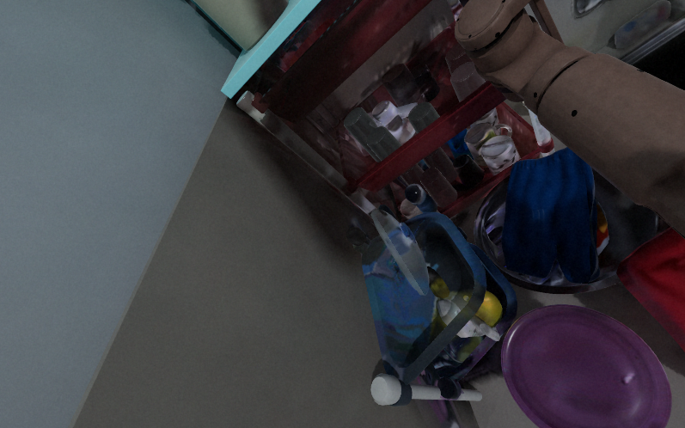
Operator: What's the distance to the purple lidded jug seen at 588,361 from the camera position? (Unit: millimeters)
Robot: 278 mm
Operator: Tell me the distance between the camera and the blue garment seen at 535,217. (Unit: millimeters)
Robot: 456 mm
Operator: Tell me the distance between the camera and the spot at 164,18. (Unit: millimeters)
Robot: 478 mm
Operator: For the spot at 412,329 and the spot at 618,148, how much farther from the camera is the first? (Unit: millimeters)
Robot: 244 mm
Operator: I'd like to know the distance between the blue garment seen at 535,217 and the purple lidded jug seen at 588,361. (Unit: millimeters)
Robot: 259 mm
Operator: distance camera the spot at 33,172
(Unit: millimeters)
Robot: 223 mm
